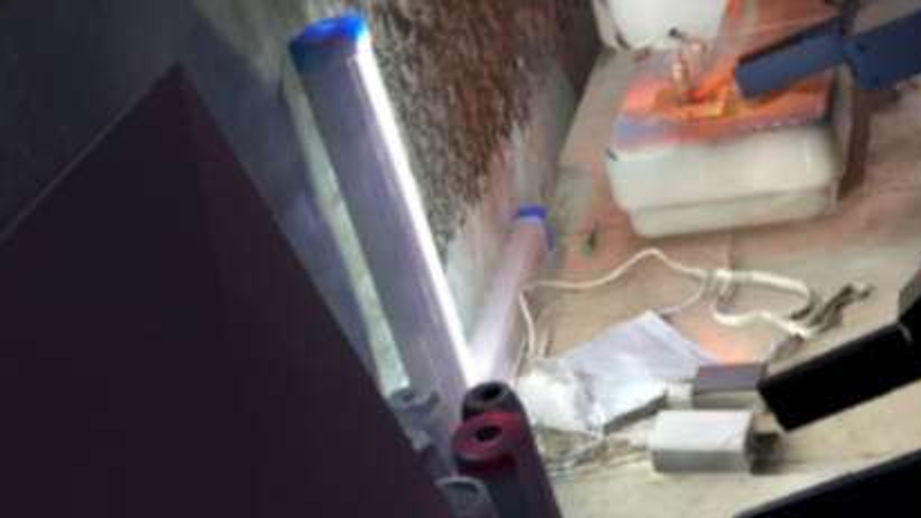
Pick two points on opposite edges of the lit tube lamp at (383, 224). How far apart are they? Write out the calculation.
Actual span ≈ 4.3 cm
Opposite edges: (356, 234), (423, 212)
Apparent span = √((423 - 356)² + (234 - 212)²) = 71 px
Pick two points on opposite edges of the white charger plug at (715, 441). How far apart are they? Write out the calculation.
Actual span ≈ 8.9 cm
Opposite edges: (630, 441), (777, 441)
Apparent span = 777 - 630 = 147 px
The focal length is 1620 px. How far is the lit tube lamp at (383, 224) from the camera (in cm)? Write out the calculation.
Depth = focal length × actual span / apparent span = 1620 × 4.3 / 71 = 98.1 cm
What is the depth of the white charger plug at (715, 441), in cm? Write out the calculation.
Depth = focal length × actual span / apparent span = 1620 × 8.9 / 147 = 98.1 cm
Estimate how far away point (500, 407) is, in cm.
91.7
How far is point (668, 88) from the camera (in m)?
1.34
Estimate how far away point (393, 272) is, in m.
0.96
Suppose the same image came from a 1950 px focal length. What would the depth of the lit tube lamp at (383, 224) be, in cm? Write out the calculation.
Depth = focal length × actual span / apparent span = 1950 × 4.3 / 71 = 118.1 cm
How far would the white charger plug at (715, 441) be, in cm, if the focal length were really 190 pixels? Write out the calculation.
Depth = focal length × actual span / apparent span = 190 × 8.9 / 147 = 11.5 cm
